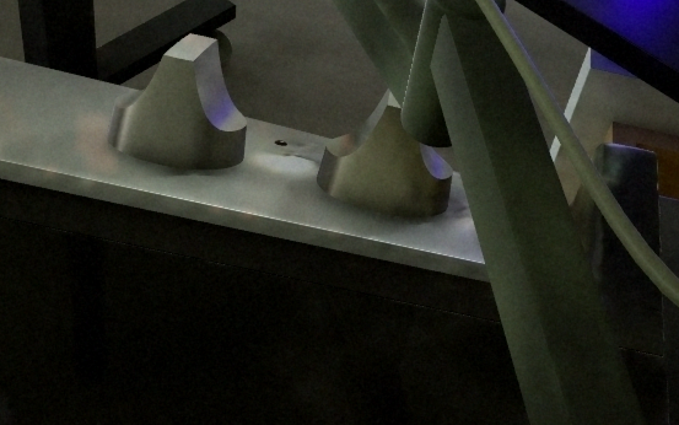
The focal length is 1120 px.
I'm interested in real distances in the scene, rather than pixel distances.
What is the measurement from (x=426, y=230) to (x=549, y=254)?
137 millimetres

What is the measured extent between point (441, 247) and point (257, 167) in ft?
0.26

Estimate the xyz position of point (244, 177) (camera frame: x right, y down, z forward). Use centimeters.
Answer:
(-3.3, -1.2, 39.7)

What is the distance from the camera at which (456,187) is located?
436 mm

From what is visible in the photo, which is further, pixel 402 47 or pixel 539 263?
pixel 402 47

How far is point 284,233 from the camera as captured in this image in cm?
36.4

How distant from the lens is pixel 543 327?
0.763 ft

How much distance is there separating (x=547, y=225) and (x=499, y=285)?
0.02 metres

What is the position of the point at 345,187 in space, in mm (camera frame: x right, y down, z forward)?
(2, -9, 389)

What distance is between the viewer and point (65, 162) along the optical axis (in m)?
0.38

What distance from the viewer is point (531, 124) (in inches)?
10.74

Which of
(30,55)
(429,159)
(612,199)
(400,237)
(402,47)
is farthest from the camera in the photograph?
(30,55)

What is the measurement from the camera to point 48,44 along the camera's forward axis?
4.628ft

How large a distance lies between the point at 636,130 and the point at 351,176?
21.4 centimetres

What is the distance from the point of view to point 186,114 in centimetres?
38.4

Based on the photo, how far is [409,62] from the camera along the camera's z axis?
32.8cm

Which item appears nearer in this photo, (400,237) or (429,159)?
(400,237)

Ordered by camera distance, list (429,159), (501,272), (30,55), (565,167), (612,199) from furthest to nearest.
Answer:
(30,55) > (565,167) > (429,159) > (501,272) > (612,199)

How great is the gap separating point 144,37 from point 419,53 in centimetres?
133.4

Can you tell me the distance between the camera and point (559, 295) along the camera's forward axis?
0.782 feet

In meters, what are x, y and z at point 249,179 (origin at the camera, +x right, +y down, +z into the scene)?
(-0.031, -0.011, 0.395)

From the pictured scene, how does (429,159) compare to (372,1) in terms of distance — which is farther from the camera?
(429,159)

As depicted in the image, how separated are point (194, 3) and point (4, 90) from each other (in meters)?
1.26
